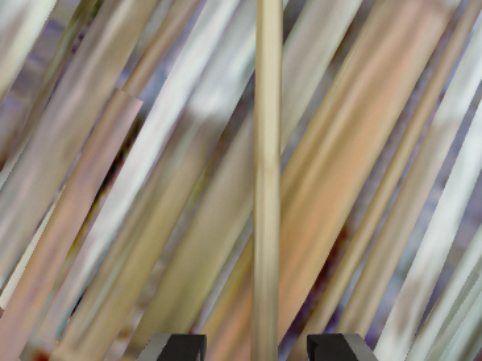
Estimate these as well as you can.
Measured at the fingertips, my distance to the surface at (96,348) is 5.4 cm.
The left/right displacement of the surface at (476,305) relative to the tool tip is 7.1 cm right.
